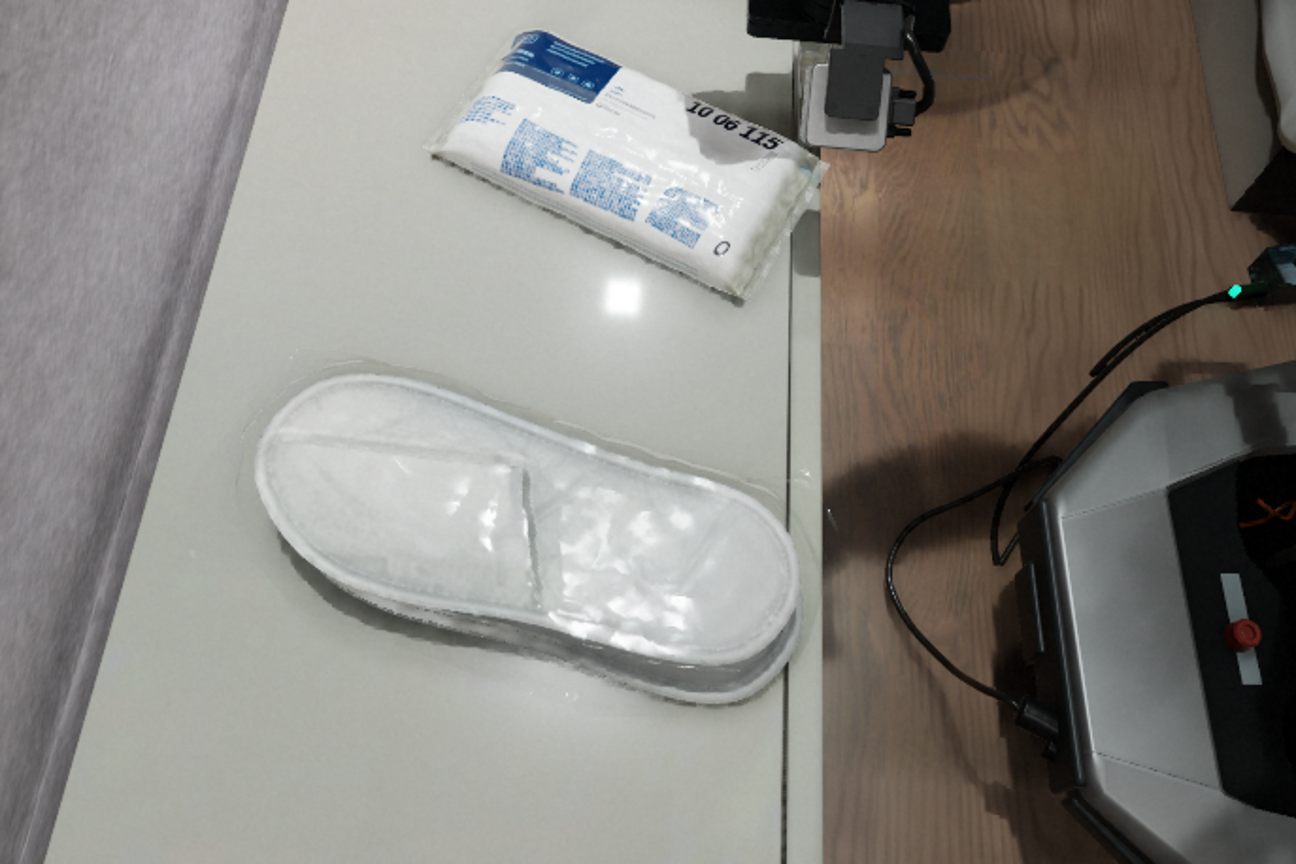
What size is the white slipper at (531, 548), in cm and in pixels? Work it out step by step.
Real size: about 31.0 cm
Edges: (203, 464), (814, 622)
Size in the image = sqrt((814 - 203)^2 + (622 - 464)^2) = 631 px
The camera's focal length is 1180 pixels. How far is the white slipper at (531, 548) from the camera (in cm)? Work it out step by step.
Distance = focal length * real size / size in the image = 1180 * 31.0 / 631 = 58.0 cm
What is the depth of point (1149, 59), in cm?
158.5
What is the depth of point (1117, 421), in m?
1.054
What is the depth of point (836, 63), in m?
0.578
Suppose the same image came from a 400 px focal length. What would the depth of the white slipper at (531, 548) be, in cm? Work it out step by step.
Distance = focal length * real size / size in the image = 400 * 31.0 / 631 = 19.7 cm
